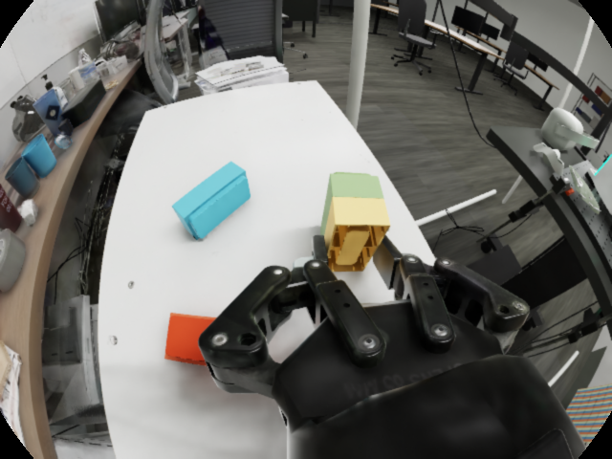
Q1. Tell me how far into the scene the green toy block seen at (x=341, y=186) sits, measured from the camera.
1: 287 millimetres
2: 143 millimetres
3: 575 millimetres
4: 72 millimetres
A1. 2

Q2. Tell me how far into the scene the headset seen at (x=565, y=137) sits, measured from the camera.
1: 295 millimetres
2: 878 millimetres
3: 509 millimetres
4: 1514 millimetres
A2. 1

Q3. Estimate the distance that separates the blue toy block seen at (x=231, y=195) and the dark grey-blue cup seen at (x=32, y=181).
1: 300 millimetres
2: 573 millimetres
3: 157 millimetres
4: 82 millimetres
A3. 2

Q4. how far away is the yellow toy brick seen at (x=346, y=243) from the camera in this shot
1: 330 millimetres
2: 222 millimetres
3: 149 millimetres
A4. 3

Q5. Out of the blue toy block seen at (x=231, y=195) and pixel (x=130, y=169), which is closer in?
1: pixel (x=130, y=169)
2: the blue toy block seen at (x=231, y=195)
A5. 2

